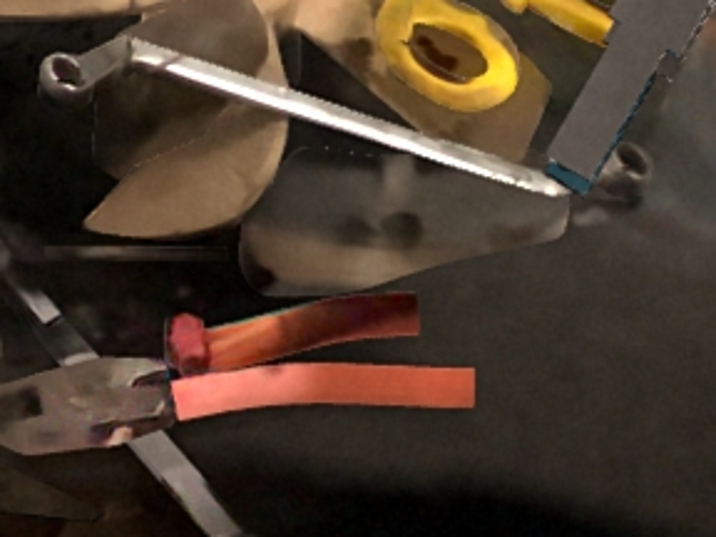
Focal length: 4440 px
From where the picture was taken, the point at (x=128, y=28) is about 1.64 meters away.
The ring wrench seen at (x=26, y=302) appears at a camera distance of 1.62 meters.
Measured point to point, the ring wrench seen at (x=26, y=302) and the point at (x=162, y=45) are 0.11 meters apart.
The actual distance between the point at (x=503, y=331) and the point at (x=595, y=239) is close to 0.06 meters.
